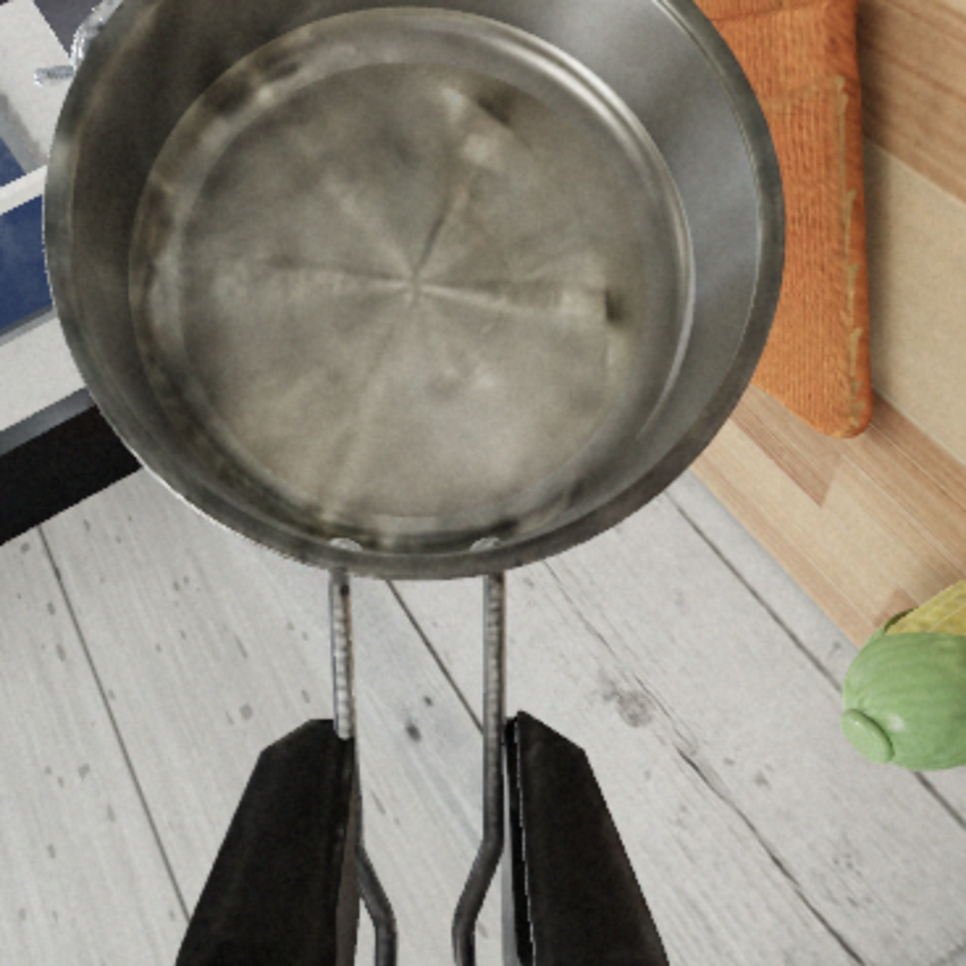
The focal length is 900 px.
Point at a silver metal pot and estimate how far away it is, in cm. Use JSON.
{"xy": [347, 158], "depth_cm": 14.7}
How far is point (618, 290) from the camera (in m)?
0.15
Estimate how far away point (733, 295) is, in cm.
12.6
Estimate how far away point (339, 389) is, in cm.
14.3
